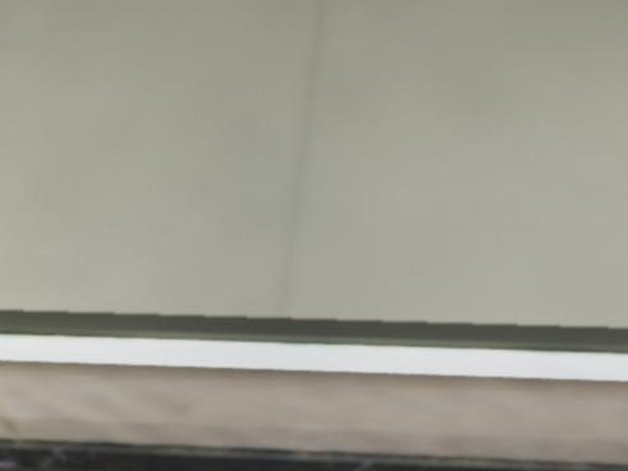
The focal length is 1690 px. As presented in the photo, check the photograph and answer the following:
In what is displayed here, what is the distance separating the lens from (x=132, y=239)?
0.615 metres

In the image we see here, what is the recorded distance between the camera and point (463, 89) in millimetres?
525

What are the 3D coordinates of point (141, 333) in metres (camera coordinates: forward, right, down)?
(0.671, -0.069, 0.039)

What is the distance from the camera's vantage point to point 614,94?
0.520 m

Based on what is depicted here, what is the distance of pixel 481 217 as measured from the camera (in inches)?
22.86

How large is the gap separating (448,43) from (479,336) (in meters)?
0.169

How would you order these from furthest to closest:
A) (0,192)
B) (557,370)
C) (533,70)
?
1. (557,370)
2. (0,192)
3. (533,70)

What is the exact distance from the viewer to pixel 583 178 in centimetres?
55.7

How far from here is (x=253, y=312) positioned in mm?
649

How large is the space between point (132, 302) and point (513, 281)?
0.148 m

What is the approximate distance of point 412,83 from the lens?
0.526 metres

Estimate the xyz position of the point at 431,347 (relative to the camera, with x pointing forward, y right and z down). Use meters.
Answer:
(0.656, 0.046, 0.044)

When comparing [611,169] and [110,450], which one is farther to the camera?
[110,450]

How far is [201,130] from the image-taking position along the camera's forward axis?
0.557 metres

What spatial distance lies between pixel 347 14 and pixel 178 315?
0.630 feet

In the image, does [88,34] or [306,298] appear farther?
[306,298]

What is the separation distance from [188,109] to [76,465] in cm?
24.9

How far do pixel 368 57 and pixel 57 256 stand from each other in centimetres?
17.1

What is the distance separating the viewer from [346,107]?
1.769 feet

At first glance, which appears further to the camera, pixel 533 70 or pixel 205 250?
pixel 205 250

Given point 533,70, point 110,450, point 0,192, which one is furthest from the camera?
point 110,450

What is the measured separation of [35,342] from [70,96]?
0.160 metres

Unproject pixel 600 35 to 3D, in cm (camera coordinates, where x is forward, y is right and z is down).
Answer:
(49.8, 8.5, -5.9)
